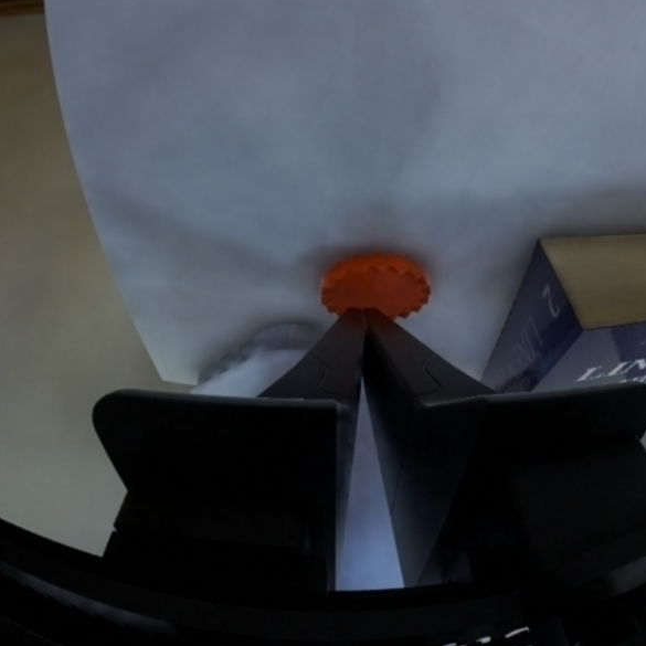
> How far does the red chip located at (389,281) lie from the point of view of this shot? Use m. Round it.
0.10 metres
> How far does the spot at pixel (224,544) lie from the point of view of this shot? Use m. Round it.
0.04 metres
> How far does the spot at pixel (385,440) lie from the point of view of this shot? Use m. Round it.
0.08 metres
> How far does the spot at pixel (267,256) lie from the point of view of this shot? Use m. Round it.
0.10 metres
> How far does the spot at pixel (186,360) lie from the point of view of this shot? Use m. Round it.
0.18 metres
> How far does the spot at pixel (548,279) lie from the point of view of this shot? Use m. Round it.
0.09 metres
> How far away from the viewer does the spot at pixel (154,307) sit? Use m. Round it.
0.13 metres
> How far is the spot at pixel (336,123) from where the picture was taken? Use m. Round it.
0.06 metres
